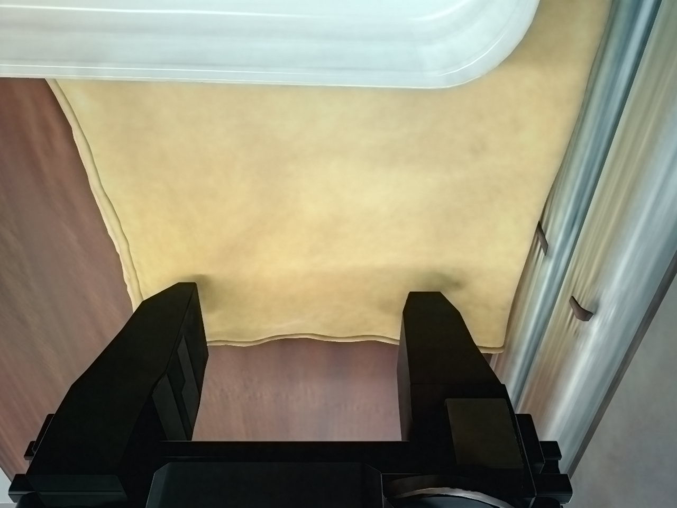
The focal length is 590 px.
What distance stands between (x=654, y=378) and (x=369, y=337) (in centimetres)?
7.3

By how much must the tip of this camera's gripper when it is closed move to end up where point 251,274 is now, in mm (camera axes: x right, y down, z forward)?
(-12, -8, 2)

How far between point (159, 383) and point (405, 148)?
0.067m

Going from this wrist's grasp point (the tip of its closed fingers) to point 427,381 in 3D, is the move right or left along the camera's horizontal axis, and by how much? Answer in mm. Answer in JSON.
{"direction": "right", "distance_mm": 26}

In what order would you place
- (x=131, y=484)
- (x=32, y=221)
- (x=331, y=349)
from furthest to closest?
(x=331, y=349) → (x=32, y=221) → (x=131, y=484)

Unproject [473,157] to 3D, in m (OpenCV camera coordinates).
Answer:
(0.028, -0.020, 0.122)

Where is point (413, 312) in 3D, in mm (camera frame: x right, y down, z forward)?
(17, 13, 130)

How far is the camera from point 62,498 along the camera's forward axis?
98 mm

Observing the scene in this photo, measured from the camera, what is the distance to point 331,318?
0.515ft

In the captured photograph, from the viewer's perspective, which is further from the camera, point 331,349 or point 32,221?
point 331,349

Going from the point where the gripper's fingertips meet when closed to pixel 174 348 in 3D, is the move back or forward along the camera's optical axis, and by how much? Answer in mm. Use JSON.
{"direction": "back", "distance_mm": 26}

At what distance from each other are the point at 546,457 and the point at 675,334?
31 mm

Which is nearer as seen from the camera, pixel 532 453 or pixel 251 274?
pixel 532 453

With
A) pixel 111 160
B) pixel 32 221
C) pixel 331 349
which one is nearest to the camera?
pixel 111 160

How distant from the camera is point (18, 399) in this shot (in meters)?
0.190

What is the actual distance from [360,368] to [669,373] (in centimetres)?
9.4

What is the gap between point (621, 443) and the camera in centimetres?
12.1

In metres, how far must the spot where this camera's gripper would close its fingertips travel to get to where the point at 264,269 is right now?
0.013

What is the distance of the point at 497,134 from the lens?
0.389 ft

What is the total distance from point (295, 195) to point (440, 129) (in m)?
0.035

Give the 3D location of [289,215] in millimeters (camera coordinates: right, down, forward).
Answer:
(-11, -9, 133)

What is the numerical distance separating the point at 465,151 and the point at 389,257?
34 millimetres

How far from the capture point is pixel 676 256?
0.101 metres

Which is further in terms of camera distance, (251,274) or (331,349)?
(331,349)

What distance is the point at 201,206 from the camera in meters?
0.130

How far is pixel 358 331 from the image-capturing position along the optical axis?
0.161m

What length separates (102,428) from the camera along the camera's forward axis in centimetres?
9.9
